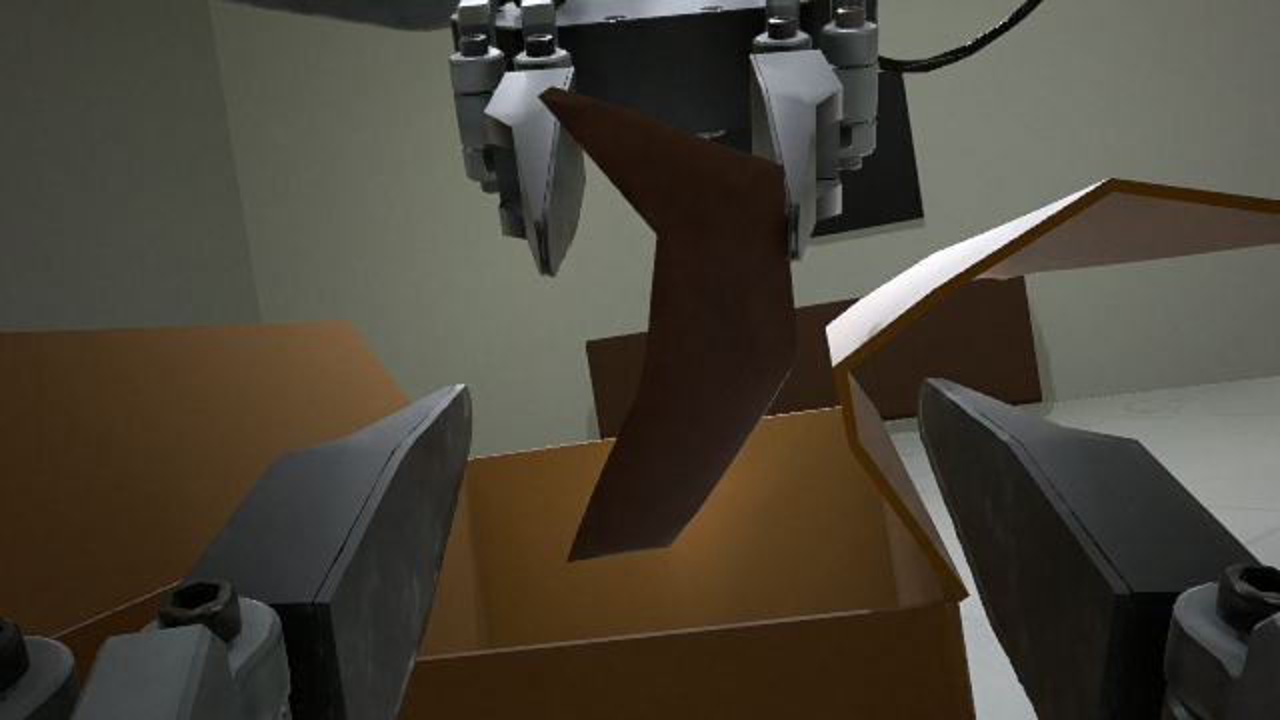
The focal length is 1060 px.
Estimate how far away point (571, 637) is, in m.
1.071
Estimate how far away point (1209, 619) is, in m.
0.072
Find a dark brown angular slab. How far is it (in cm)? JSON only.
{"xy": [681, 189], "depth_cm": 13.0}
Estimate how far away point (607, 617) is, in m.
1.064
